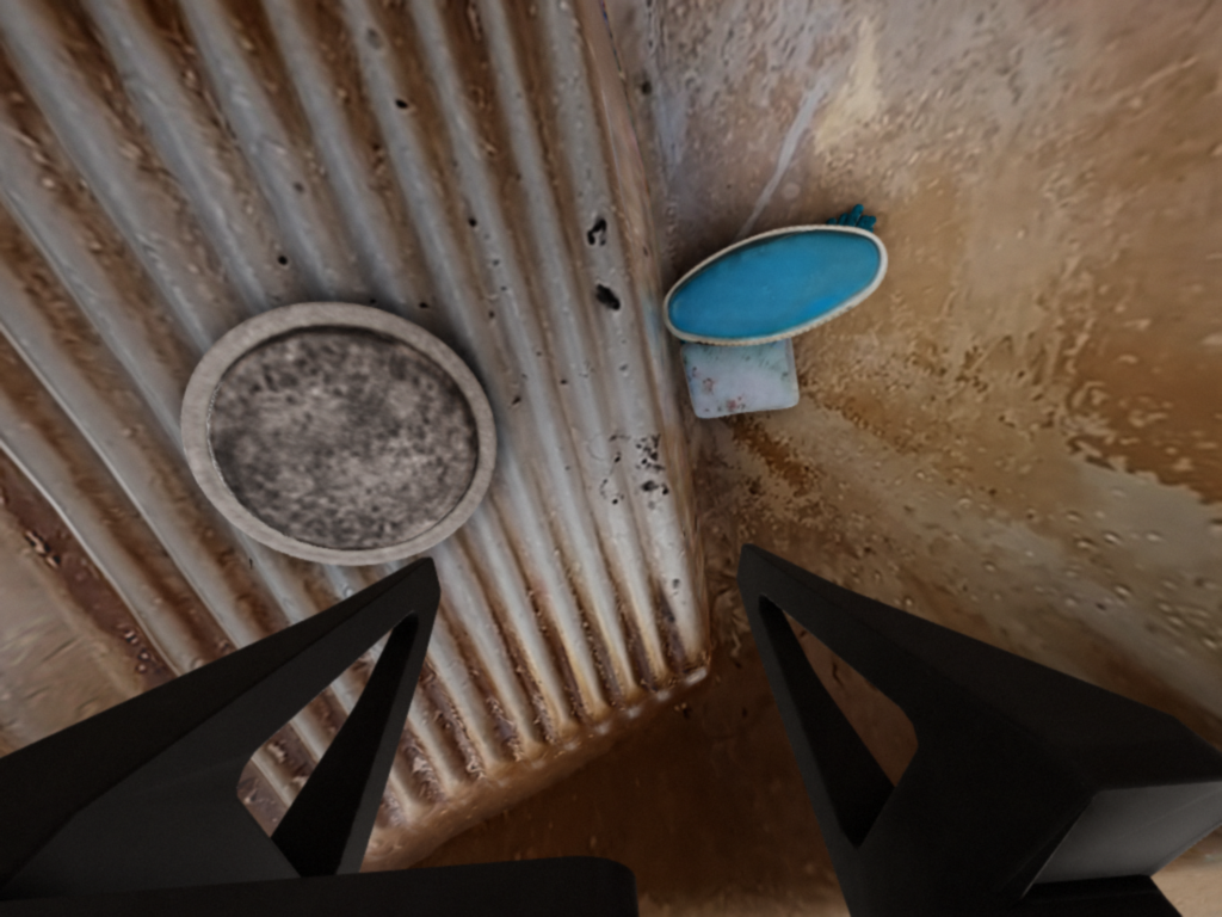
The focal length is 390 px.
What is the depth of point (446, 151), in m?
0.139
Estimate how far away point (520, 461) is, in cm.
17.5
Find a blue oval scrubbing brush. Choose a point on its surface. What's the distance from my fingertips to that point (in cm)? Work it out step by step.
Where the fingertips would meet: pixel (590, 569), depth ≈ 11.4 cm
Blue oval scrubbing brush: pixel (733, 285), depth ≈ 24.2 cm
Ahead = object depth - fingertip depth = 24.2 - 11.4 = 12.8 cm
Right of the fingertips ≈ 8.3 cm
Down from the fingertips ≈ -14.0 cm
Distance = √(ahead² + right² + down²) = √(12.8² + 8.3² + (-14.0)²) = 20.7 cm
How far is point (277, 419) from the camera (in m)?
0.126
